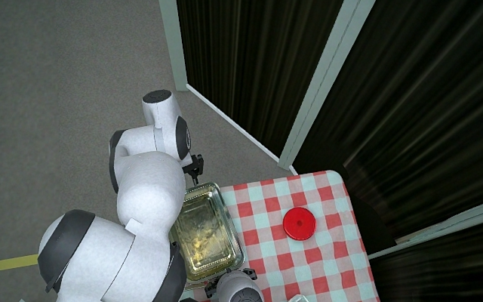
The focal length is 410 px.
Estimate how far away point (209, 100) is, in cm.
204.6
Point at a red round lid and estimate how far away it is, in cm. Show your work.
Pixel: (299, 224)
Edge pixels: (282, 223), (316, 223)
Size in pixels = 316 − 282 = 34 px
Physical size ≈ 9.9 cm
Depth = focal length × physical size / size in pixels = 410 × 9.9 / 34 = 119.4 cm
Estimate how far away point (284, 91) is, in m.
1.458
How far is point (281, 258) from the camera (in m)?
1.162
